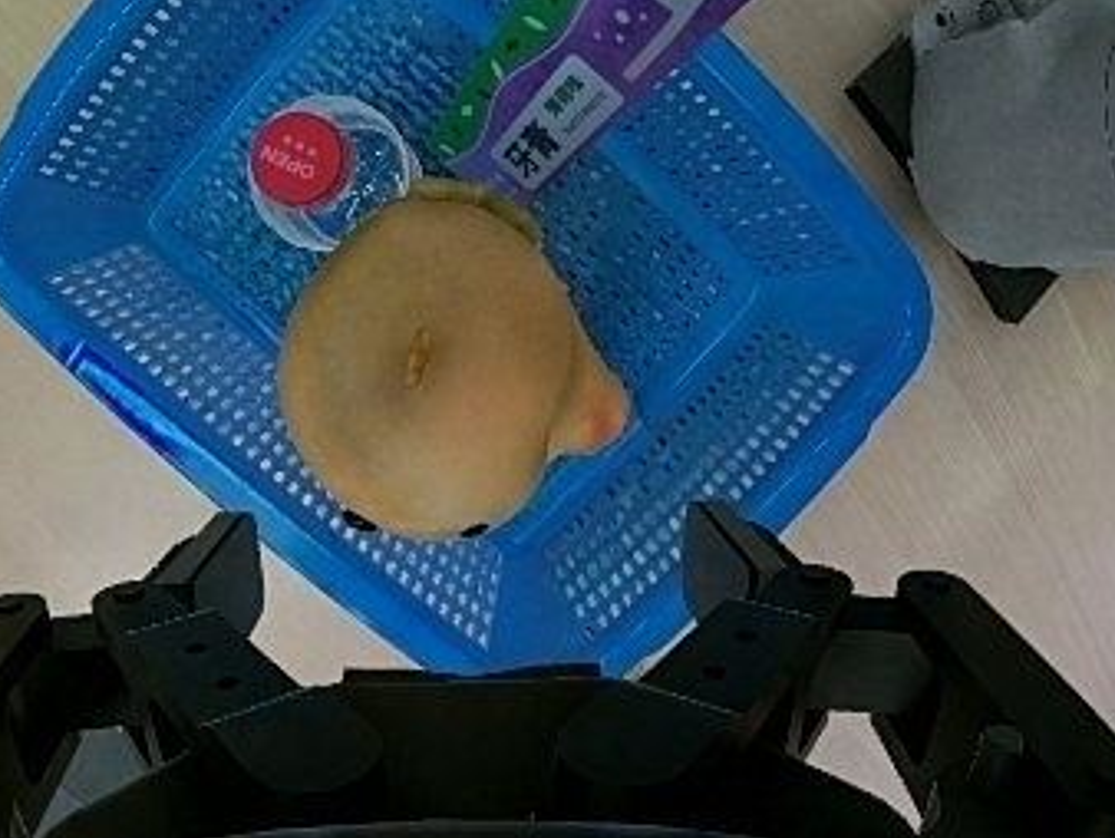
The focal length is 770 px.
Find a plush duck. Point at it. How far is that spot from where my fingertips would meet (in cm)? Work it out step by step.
Where the fingertips would meet: pixel (471, 543), depth ~ 15.6 cm
Plush duck: pixel (443, 381), depth ~ 18.1 cm
Ahead = object depth - fingertip depth = 18.1 - 15.6 = 2.5 cm
Right of the fingertips ~ -0.6 cm
Down from the fingertips ~ -3.4 cm
Distance = sqrt(ahead**2 + right**2 + down**2) = sqrt(2.5**2 + (-0.6)**2 + (-3.4)**2) = 4.3 cm
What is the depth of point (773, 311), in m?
0.373
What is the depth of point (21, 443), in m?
0.406
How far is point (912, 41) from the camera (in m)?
0.331
